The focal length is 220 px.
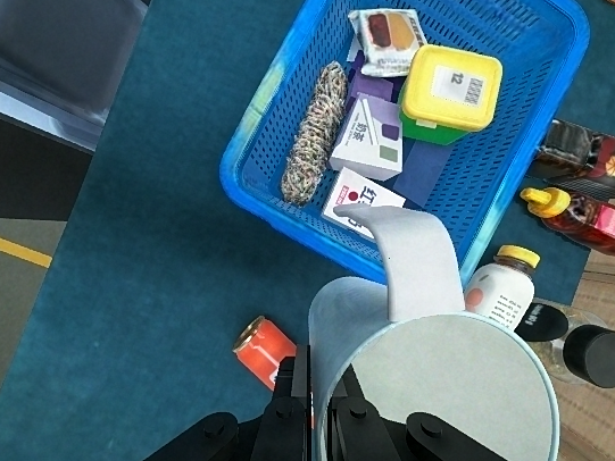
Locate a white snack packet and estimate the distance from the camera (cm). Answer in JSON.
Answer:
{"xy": [377, 32], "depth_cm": 26.4}

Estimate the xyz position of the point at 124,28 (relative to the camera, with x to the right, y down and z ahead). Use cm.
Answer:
(-33.1, -36.3, 41.1)

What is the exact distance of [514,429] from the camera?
8.2cm

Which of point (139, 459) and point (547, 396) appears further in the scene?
point (139, 459)

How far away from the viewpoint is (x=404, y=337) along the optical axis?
0.149 m

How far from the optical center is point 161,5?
11.48 inches

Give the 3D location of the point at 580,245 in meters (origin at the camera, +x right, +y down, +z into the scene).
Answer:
(0.414, 0.025, 0.345)

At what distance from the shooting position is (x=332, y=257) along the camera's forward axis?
0.703 ft

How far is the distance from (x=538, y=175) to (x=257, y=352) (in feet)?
1.435

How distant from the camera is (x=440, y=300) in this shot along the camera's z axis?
0.068 m

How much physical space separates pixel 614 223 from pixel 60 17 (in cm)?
80.1

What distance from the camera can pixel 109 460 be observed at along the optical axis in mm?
279

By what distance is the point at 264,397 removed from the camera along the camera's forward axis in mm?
299

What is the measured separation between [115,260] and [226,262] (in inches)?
5.49

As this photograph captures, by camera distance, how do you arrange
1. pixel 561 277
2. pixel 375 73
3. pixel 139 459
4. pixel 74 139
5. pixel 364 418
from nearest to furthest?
pixel 364 418 → pixel 375 73 → pixel 139 459 → pixel 561 277 → pixel 74 139

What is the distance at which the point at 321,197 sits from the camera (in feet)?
1.013

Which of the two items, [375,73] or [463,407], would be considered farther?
[375,73]

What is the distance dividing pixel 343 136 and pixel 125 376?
40.4 cm

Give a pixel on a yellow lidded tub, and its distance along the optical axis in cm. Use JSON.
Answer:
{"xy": [435, 106], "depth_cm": 22.3}
